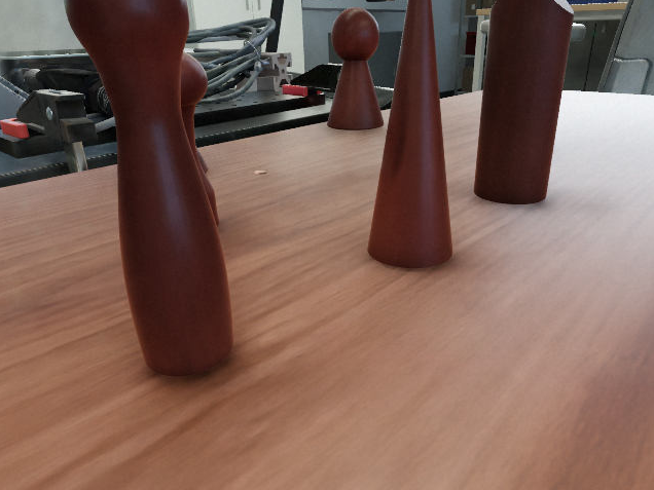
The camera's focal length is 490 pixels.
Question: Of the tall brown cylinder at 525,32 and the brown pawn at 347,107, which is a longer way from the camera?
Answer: The brown pawn

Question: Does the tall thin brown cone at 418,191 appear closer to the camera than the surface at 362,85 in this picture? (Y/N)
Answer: Y

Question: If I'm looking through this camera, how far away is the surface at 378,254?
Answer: About 0.135 metres

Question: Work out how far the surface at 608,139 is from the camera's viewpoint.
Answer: About 0.276 metres

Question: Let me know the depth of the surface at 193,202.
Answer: About 0.084 metres

